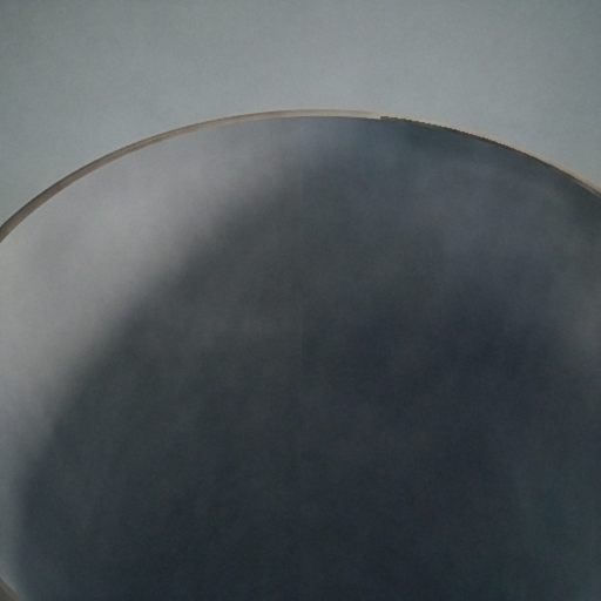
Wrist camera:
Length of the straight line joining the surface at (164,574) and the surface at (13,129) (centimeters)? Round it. 40
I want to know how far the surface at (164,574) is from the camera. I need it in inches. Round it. 4
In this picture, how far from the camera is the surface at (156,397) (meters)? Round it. 0.07
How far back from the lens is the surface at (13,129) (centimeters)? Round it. 41
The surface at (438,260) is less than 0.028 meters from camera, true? no
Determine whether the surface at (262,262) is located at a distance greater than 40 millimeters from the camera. yes
